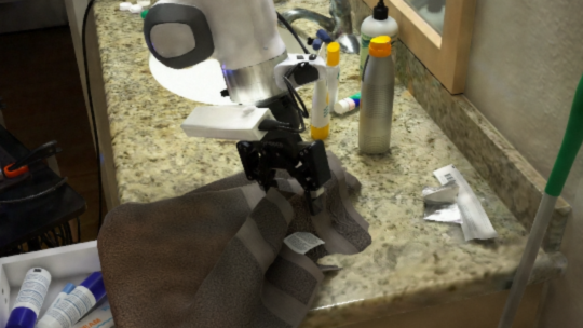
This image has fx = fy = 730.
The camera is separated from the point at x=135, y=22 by 1636 mm.
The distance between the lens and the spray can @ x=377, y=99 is 1127 mm.
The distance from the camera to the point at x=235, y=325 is 839 mm.
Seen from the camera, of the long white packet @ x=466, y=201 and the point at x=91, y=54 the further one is the point at x=91, y=54.
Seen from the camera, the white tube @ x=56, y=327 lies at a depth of 1012 mm.
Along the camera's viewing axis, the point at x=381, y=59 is 1097 mm out.
